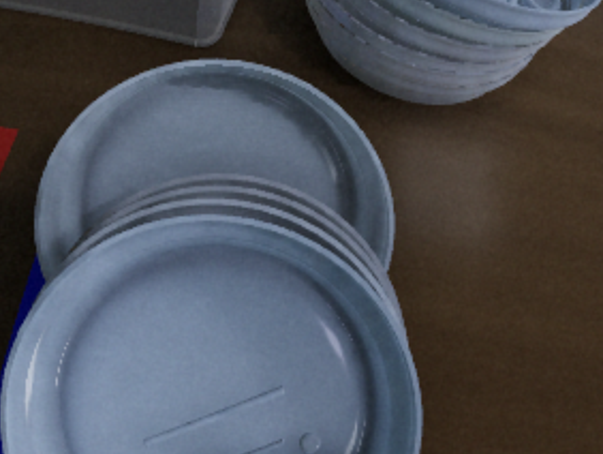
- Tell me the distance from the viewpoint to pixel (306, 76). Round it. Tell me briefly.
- It's roughly 9 inches from the lens.
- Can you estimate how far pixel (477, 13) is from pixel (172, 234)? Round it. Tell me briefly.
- About 4 inches, straight-line.
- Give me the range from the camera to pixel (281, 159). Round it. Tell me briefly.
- Roughly 6 inches from the viewpoint.
